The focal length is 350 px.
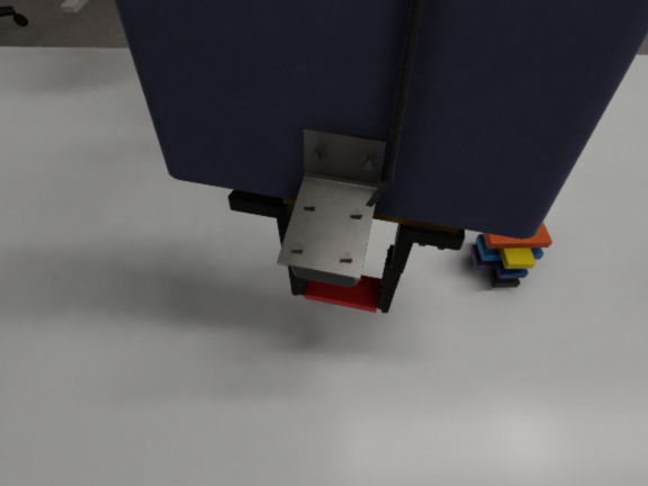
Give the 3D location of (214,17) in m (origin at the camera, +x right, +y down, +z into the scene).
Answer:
(-0.031, -0.064, 0.102)

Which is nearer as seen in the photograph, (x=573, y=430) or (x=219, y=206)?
(x=573, y=430)

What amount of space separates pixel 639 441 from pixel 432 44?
0.25m

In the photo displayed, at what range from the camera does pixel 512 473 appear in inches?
7.37

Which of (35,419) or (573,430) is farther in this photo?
(35,419)

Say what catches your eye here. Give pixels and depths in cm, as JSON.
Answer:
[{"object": "yellow domino", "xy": [512, 255], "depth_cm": 22.7}]

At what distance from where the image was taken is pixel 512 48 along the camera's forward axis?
0.09m

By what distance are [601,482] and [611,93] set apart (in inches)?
8.30

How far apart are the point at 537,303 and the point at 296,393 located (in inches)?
7.15

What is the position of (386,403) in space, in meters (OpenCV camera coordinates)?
(0.039, 0.098, 0.212)

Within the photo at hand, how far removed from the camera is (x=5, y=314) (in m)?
0.26

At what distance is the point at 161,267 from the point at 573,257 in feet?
1.06

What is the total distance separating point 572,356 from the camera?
0.22 metres

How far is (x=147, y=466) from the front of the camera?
7.90 inches

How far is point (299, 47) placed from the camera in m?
0.10

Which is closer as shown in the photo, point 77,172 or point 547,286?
point 547,286

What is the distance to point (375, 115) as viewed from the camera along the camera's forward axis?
10.7cm

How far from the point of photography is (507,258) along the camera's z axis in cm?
22.6
